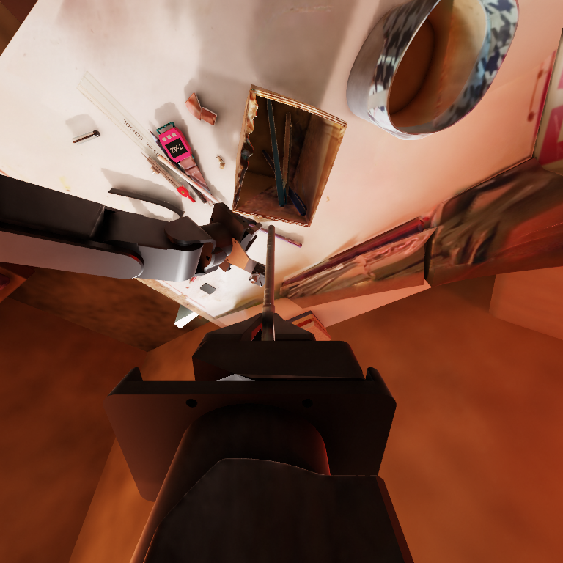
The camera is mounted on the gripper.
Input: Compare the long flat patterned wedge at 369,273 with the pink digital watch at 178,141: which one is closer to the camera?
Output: The pink digital watch, by the look of it.
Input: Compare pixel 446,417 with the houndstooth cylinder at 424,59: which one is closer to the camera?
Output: The houndstooth cylinder at 424,59, by the look of it.
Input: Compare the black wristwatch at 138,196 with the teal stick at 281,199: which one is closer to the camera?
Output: The teal stick, by the look of it.
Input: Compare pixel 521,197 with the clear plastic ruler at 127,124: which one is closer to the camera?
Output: The clear plastic ruler at 127,124, by the look of it.
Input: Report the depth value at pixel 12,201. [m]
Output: It's 0.192 m away.
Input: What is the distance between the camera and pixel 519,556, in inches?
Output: Roughly 22.2 in from the viewpoint.
